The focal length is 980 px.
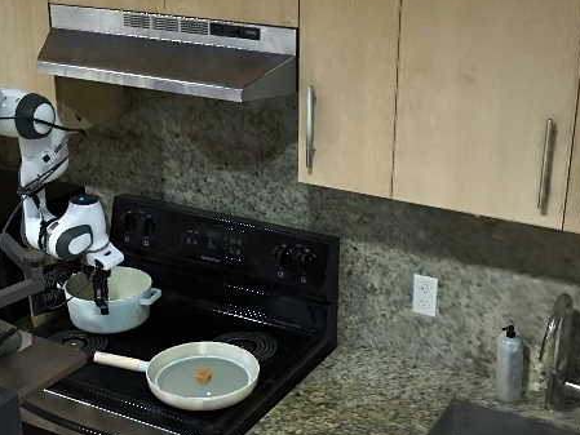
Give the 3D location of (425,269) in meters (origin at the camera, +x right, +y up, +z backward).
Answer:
(0.373, -0.142, -2.681)

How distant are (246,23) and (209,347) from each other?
86.4cm

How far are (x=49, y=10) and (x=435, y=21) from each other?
1.11 m

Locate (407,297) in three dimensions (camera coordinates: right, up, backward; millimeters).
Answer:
(330, -225, -2738)

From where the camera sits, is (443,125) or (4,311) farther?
(4,311)

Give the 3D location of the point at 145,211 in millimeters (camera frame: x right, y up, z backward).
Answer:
(-442, 20, -2983)

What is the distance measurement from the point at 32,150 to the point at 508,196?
1.10 m

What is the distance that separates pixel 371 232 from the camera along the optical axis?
2.73 meters

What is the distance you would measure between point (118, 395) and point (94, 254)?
0.37 m

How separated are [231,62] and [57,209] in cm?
96.4

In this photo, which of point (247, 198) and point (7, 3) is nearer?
point (7, 3)

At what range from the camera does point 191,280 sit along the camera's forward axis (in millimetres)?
2965

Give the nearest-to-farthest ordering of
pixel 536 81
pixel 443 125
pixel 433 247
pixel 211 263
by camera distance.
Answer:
pixel 536 81
pixel 443 125
pixel 433 247
pixel 211 263

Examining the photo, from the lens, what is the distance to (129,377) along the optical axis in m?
2.56

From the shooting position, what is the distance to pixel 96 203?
248.1 centimetres

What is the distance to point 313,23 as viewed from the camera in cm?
227.8

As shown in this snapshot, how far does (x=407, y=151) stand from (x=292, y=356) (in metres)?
0.73

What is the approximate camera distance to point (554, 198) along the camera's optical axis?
2126mm

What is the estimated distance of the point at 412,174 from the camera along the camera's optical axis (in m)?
2.27

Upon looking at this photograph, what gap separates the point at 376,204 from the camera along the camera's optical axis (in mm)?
2692

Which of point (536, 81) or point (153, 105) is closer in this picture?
point (536, 81)

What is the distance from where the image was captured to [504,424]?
255.8 centimetres

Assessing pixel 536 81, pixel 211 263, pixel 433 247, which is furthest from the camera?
pixel 211 263
